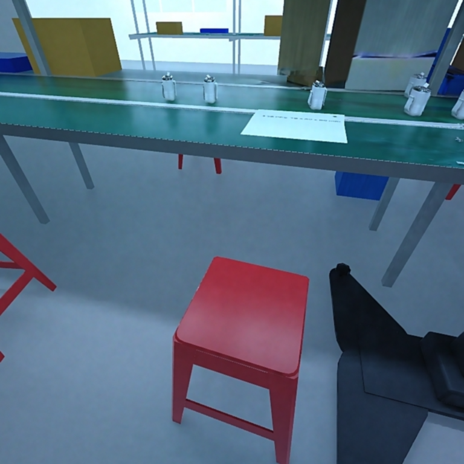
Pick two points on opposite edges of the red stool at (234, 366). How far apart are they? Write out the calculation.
Actual span ~ 43.8 cm
Opposite edges: (228, 424), (246, 262)
Span in the image = sqrt((246 - 228)**2 + (424 - 262)**2) = 163 px
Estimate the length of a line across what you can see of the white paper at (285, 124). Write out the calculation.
Actual span ~ 29.6 cm
Opposite edges: (249, 121), (344, 129)
Span in the image = sqrt((344 - 249)**2 + (129 - 121)**2) = 95 px
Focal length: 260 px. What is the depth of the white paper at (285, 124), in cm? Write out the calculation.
Distance from the camera = focal length * actual span / span in the image = 260 * 29.6 / 95 = 81.0 cm
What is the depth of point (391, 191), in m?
1.418
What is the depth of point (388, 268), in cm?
122.5
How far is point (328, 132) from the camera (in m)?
0.774
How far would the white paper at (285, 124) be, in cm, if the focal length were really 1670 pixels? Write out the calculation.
Distance from the camera = focal length * actual span / span in the image = 1670 * 29.6 / 95 = 520.3 cm
